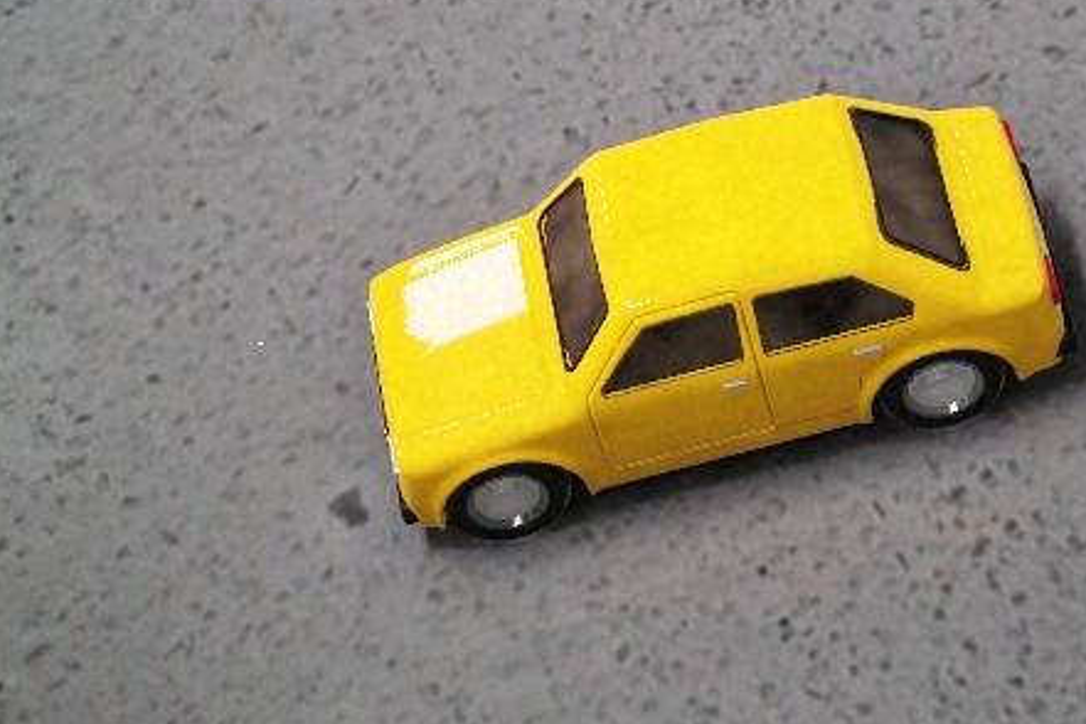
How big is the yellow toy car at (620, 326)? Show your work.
Physical size: about 10.4 cm
Endpoints: (377, 390), (1041, 217)
Apparent size = sqrt((1041 - 377)^2 + (390 - 217)^2) = 686 px
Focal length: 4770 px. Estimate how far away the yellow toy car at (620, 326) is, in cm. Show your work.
Depth = focal length * physical size / apparent size = 4770 * 10.4 / 686 = 72.3 cm
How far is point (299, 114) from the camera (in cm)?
80.3
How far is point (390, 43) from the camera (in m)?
0.810
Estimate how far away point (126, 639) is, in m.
0.732
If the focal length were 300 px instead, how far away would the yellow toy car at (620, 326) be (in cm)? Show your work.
Depth = focal length * physical size / apparent size = 300 * 10.4 / 686 = 4.5 cm
